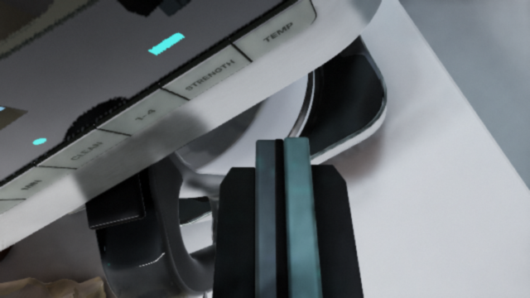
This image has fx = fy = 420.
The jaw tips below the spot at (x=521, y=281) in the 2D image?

no

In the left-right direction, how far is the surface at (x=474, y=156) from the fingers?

right: 153 mm

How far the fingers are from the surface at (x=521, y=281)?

289 mm

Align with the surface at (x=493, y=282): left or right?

right

